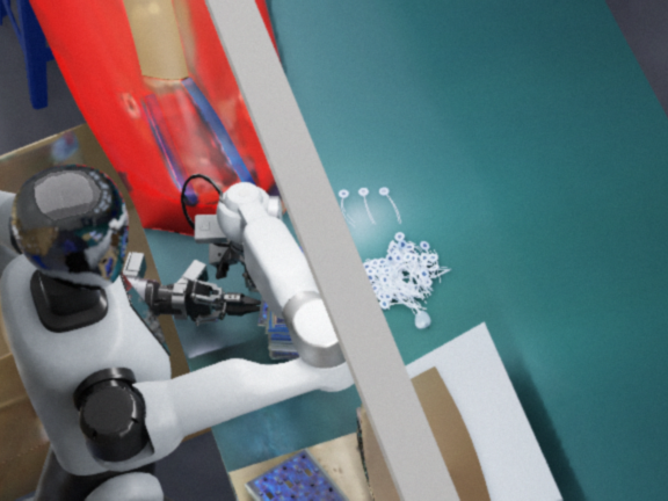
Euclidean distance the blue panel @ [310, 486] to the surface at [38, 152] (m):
1.1
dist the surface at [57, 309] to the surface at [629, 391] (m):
1.1
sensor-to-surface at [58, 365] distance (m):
3.8
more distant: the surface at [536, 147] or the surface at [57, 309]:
surface at [536, 147]
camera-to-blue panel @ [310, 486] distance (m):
4.2
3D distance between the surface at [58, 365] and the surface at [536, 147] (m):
1.2
